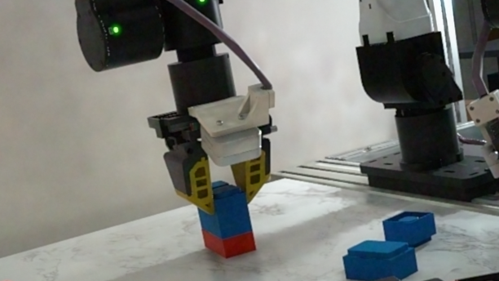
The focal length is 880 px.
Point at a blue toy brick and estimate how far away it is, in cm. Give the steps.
Position in the image: (235, 220)
Endpoints: (223, 186), (233, 236)
Size in the image = sqrt((233 - 223)^2 + (236 - 186)^2) = 51 px
Real size ≈ 5.0 cm
Depth = focal length * real size / size in the image = 880 * 5.0 / 51 = 86.3 cm
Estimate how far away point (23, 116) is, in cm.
108.7
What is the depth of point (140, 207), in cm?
116.4
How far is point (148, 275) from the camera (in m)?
0.826
